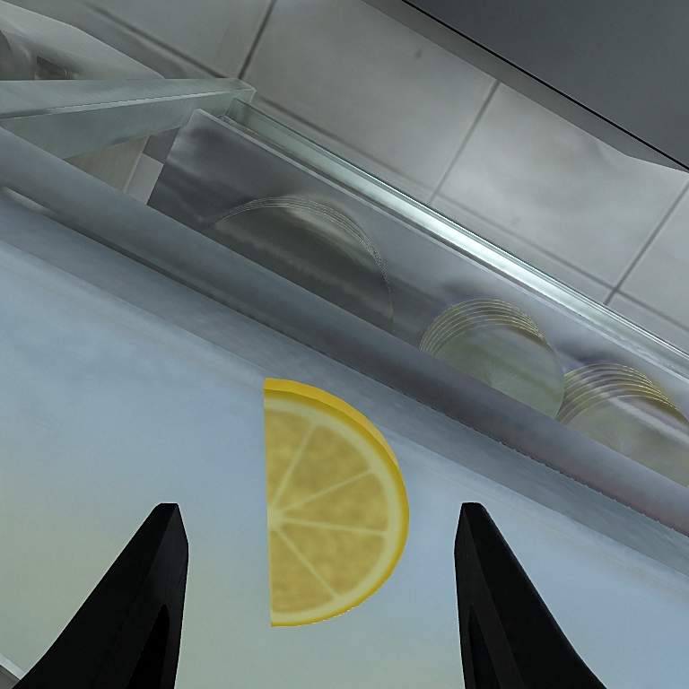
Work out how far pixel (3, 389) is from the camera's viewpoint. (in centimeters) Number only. 13.3
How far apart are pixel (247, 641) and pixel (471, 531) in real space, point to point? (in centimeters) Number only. 7.3
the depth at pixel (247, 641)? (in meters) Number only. 0.153
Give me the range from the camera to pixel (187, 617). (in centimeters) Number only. 15.2
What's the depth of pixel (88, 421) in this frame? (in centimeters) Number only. 13.5
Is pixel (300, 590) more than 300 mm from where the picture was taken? nope
